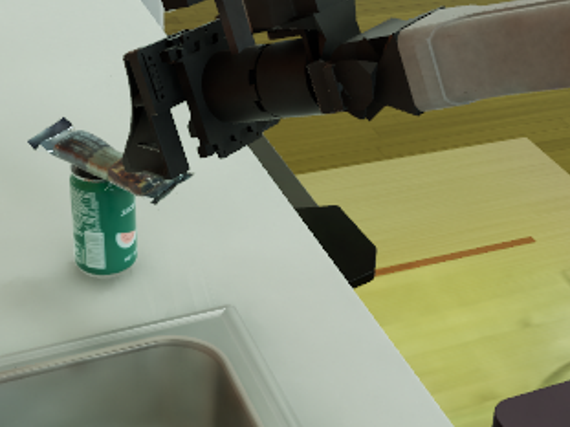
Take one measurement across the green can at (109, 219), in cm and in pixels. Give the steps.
Real size: about 5.5 cm
Opposite edges: (71, 222), (135, 218)
Size in the image = sqrt((135 - 71)^2 + (222 - 218)^2) = 64 px
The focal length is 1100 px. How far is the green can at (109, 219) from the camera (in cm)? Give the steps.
Depth = focal length * real size / size in the image = 1100 * 5.5 / 64 = 94.5 cm
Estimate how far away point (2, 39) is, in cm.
146.6
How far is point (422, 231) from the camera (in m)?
2.692
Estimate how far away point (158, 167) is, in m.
0.856
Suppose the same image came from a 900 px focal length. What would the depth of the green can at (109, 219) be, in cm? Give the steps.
Depth = focal length * real size / size in the image = 900 * 5.5 / 64 = 77.3 cm
